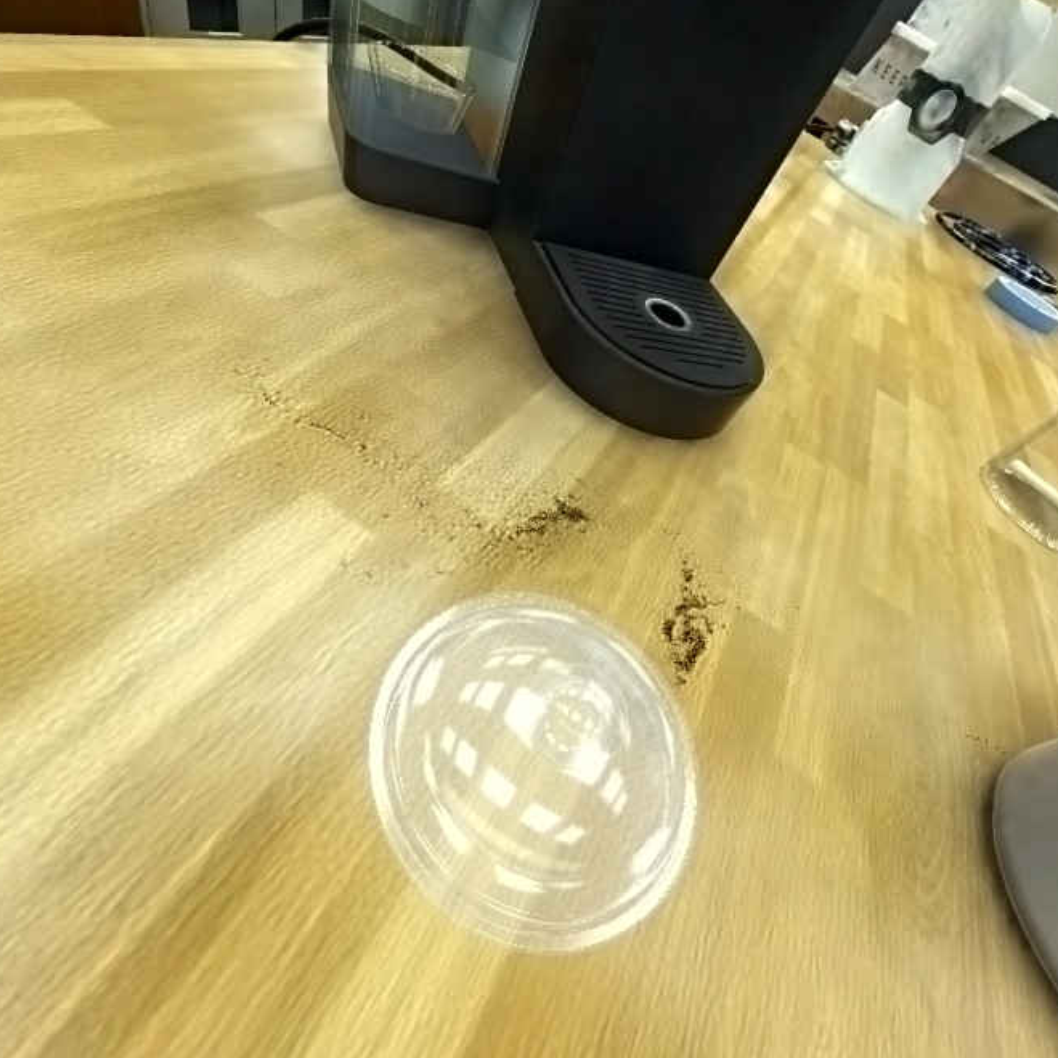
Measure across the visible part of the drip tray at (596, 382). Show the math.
Physical span ≈ 12.6 cm
Edge pixels: (517, 300), (736, 413)
Span in pixels = √((736 - 517)² + (413 - 300)²) = 246 px
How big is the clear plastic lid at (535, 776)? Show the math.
Physical span ≈ 9.0 cm
Edge pixels: (402, 643), (662, 903)
Span in pixels = √((662 - 402)² + (903 - 643)²) = 368 px
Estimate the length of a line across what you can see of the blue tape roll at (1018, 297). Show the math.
Physical span ≈ 9.9 cm
Edge pixels: (990, 283), (1057, 327)
Span in pixels = √((1057 - 990)² + (327 - 283)²) = 80 px
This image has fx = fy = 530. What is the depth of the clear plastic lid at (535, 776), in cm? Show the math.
Depth = focal length · physical span / span in pixels = 530 · 9.0 / 368 = 13.0 cm
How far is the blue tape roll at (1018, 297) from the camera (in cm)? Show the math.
Depth = focal length · physical span / span in pixels = 530 · 9.9 / 80 = 65.6 cm
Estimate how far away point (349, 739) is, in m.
0.136
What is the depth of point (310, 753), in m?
0.131
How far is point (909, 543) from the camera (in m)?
0.282
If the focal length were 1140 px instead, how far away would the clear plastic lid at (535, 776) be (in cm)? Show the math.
Depth = focal length · physical span / span in pixels = 1140 · 9.0 / 368 = 27.9 cm
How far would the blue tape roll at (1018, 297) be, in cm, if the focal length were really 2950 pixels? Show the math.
Depth = focal length · physical span / span in pixels = 2950 · 9.9 / 80 = 365.1 cm
